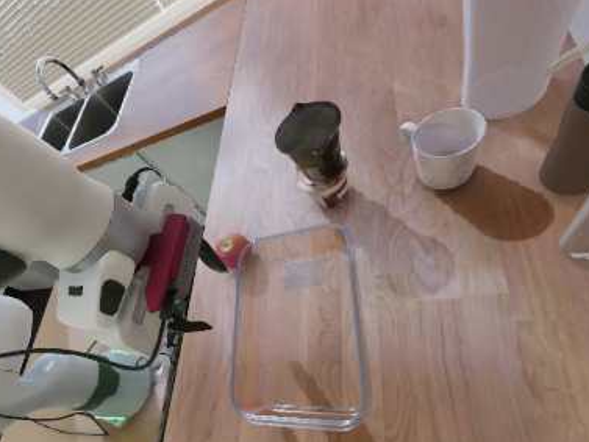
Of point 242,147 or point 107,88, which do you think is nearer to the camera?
point 242,147

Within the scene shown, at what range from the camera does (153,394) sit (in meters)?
0.65

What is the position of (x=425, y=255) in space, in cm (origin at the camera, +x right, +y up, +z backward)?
(17.6, -5.6, -49.8)

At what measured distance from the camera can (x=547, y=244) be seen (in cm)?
46.0

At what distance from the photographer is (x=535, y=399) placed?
377mm

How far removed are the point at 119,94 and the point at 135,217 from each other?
4.697 feet

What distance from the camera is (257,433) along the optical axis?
0.43 m

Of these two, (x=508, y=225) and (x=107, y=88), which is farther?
(x=107, y=88)

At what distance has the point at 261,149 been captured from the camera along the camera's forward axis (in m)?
0.74

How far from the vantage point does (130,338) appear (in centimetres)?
26.2

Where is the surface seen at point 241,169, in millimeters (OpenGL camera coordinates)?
(-141, 114, -735)

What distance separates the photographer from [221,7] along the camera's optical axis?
1.22 meters

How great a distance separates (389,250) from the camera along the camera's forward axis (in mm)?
518

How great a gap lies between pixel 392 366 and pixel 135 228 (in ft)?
1.22

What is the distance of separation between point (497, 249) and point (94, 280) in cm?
49.1

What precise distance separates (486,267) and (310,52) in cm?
65.9

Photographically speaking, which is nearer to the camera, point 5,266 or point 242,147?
point 5,266
